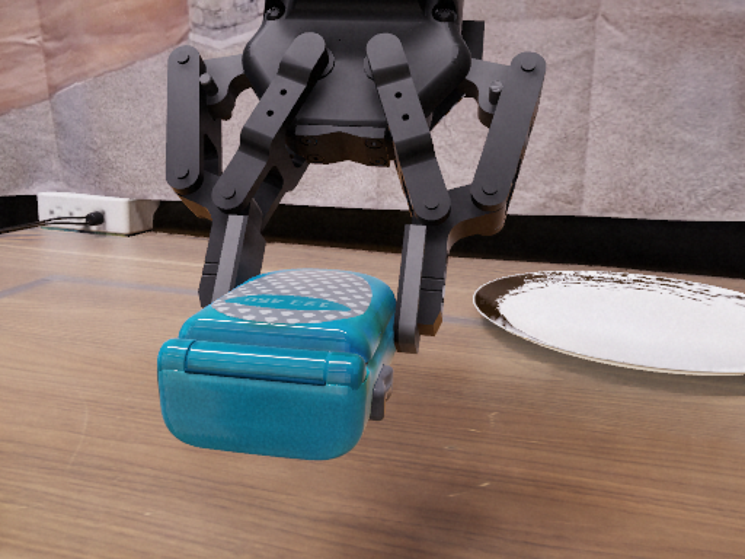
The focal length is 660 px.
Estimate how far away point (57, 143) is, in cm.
86.9
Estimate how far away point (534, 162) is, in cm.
70.2
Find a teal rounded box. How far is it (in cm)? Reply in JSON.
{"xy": [284, 358], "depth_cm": 15.4}
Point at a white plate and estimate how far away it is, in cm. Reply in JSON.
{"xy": [648, 341], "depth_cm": 49.6}
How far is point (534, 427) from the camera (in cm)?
36.2
